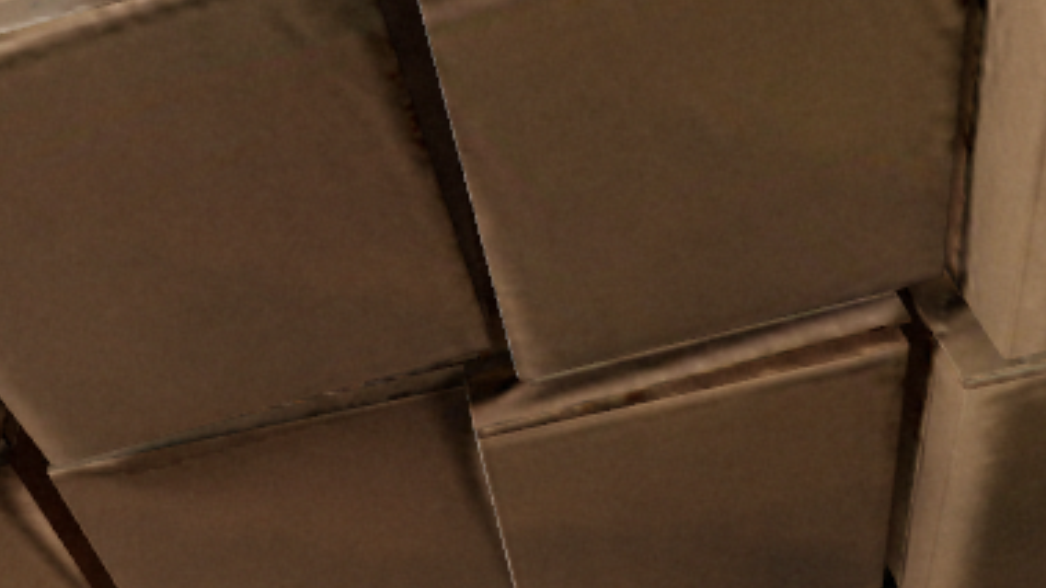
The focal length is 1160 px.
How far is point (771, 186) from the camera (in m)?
0.214
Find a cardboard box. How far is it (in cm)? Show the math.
Position in the image: (683, 142)
Edges: (449, 122), (962, 71)
Apparent size = √((962 − 449)² + (122 − 71)²) = 516 px
Physical size ≈ 9.0 cm
Distance = focal length × physical size / apparent size = 1160 × 9.0 / 516 = 20.2 cm
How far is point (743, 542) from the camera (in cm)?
26.9
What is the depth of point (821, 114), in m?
0.205
